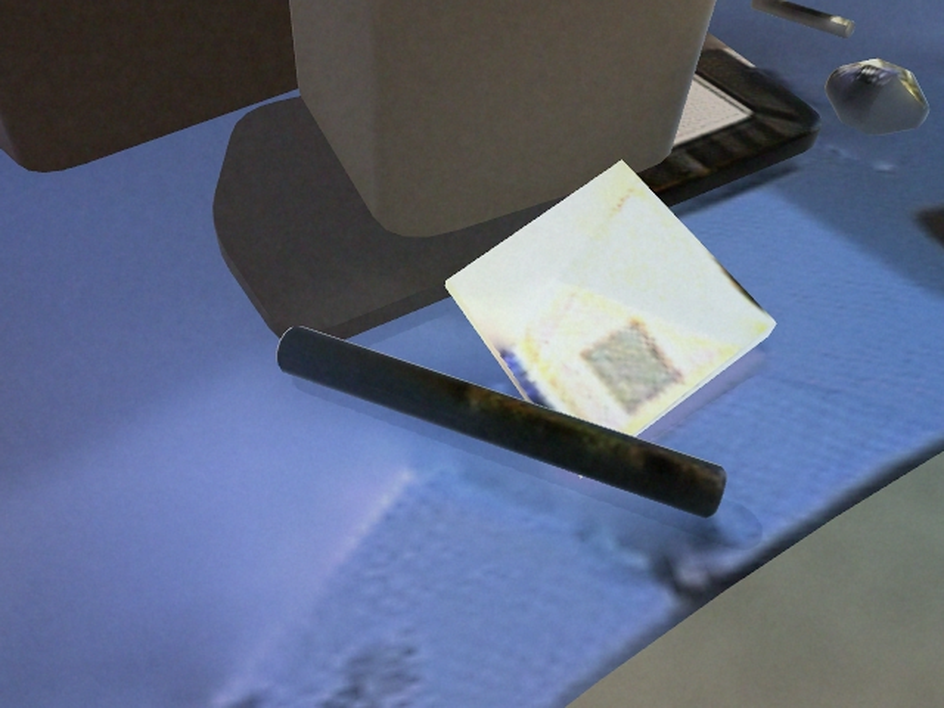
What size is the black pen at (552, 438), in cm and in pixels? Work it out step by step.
Real size ≈ 13.0 cm
Edge pixels: (277, 346), (722, 495)
Size in pixels = sqrt((722 - 277)^2 + (495 - 346)^2) = 469 px
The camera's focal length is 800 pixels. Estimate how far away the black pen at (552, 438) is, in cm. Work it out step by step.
Distance from the camera = focal length * real size / size in pixels = 800 * 13.0 / 469 = 22.2 cm
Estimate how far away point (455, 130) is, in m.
0.248
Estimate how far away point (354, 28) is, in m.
0.241
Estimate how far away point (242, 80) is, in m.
0.330
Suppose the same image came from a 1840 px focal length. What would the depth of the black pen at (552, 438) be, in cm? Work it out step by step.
Distance from the camera = focal length * real size / size in pixels = 1840 * 13.0 / 469 = 51.0 cm
